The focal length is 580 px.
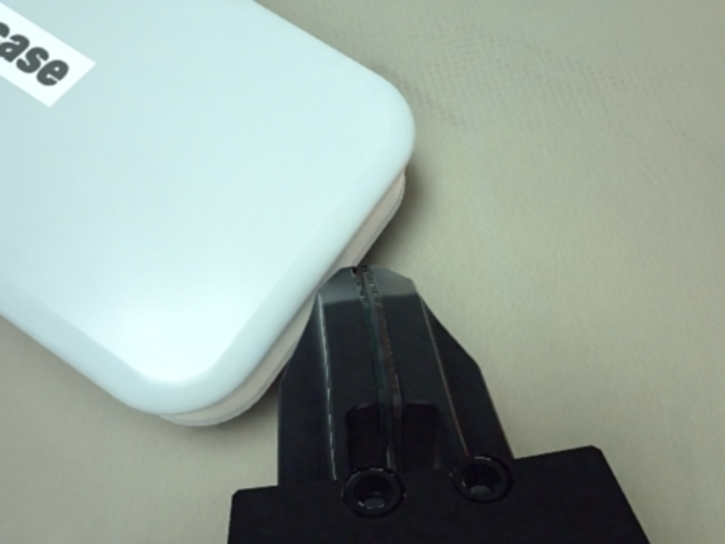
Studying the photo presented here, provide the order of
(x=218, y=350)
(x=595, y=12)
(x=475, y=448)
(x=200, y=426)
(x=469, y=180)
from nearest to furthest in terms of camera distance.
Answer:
(x=475, y=448) < (x=218, y=350) < (x=200, y=426) < (x=469, y=180) < (x=595, y=12)

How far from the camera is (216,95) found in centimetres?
12.7

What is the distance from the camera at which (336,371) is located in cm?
8.6

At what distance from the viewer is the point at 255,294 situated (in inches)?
4.43

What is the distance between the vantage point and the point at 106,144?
12.2 centimetres

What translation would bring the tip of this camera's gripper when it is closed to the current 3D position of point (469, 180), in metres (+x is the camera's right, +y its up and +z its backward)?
(0.030, 0.026, -0.025)

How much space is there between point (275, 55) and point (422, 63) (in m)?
0.054

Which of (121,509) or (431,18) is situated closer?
(121,509)

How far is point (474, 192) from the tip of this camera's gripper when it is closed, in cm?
4.5

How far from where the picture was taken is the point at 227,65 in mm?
130

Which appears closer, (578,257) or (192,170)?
(192,170)

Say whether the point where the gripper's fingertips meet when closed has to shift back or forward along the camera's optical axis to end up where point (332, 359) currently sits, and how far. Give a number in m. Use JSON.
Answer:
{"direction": "back", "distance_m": 0.043}

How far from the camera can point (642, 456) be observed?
133 mm

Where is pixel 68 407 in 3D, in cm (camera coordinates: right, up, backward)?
(-6.6, -3.0, -13.2)

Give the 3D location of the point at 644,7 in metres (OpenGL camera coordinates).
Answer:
(0.089, 0.084, -0.180)

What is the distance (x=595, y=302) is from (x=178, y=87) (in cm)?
11.2

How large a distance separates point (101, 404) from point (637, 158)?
15.3 centimetres

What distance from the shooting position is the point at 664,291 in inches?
5.80

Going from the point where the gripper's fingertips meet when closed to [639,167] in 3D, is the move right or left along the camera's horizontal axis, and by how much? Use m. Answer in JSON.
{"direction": "right", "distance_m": 0.079}

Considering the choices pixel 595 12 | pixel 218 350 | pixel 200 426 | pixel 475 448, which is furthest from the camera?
pixel 595 12

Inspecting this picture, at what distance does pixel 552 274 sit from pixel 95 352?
0.351 ft

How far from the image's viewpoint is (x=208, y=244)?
116 mm

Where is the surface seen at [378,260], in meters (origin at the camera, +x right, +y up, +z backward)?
(0.004, 0.003, -0.147)

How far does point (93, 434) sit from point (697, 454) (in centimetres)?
13.9

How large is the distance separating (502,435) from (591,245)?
86mm

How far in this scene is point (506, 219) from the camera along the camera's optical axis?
152 mm

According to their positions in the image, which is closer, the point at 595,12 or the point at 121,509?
the point at 121,509
